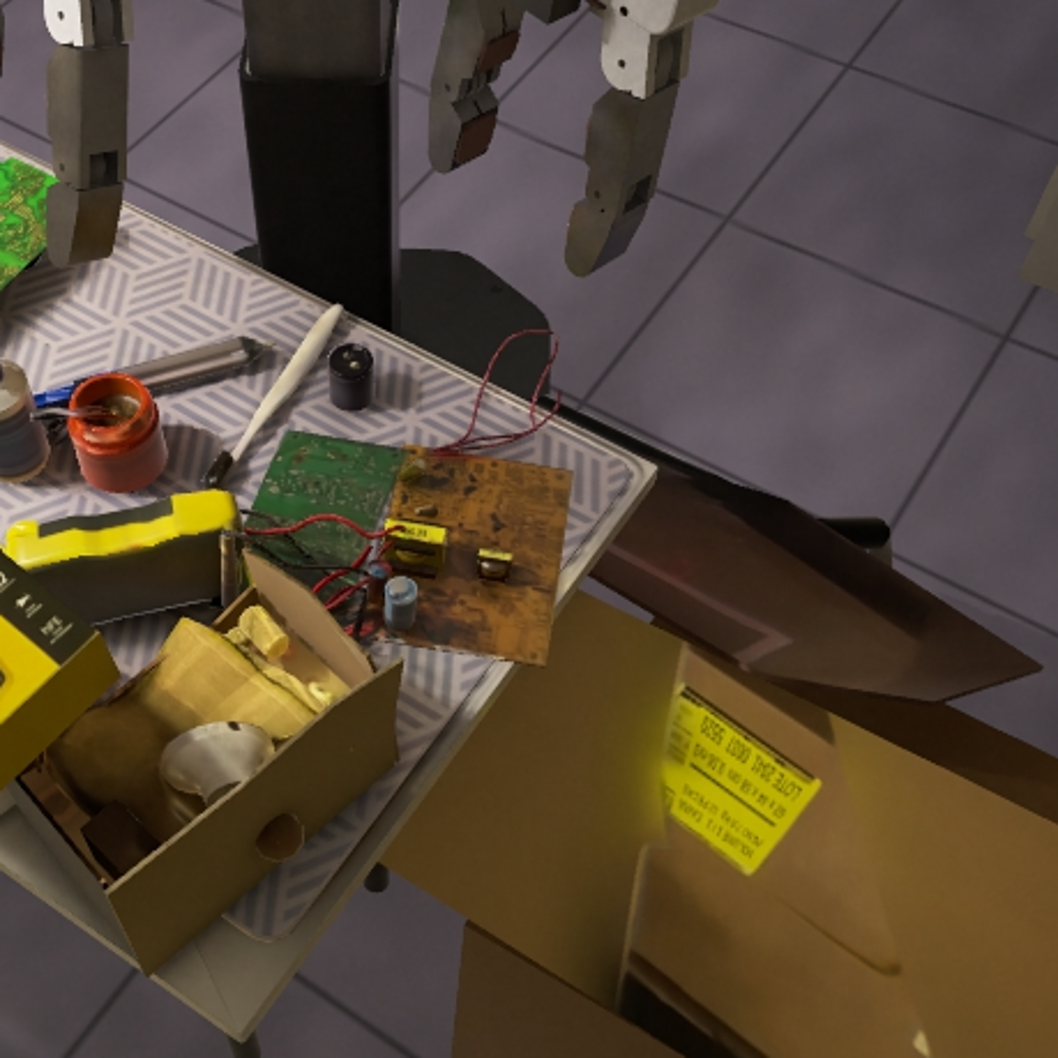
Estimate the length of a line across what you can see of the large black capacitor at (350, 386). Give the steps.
True span ≈ 5.0 cm
Opposite edges: (350, 344), (350, 412)
Span in the image = 412 - 344 = 68 px
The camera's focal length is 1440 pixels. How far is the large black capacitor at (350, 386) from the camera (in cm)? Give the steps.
Distance from the camera = focal length × true span / span in the image = 1440 × 5.0 / 68 = 105.9 cm
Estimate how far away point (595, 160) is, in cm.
79.9
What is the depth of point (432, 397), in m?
1.081
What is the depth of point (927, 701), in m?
1.050
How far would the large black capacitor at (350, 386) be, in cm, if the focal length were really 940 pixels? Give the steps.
Distance from the camera = focal length × true span / span in the image = 940 × 5.0 / 68 = 69.1 cm
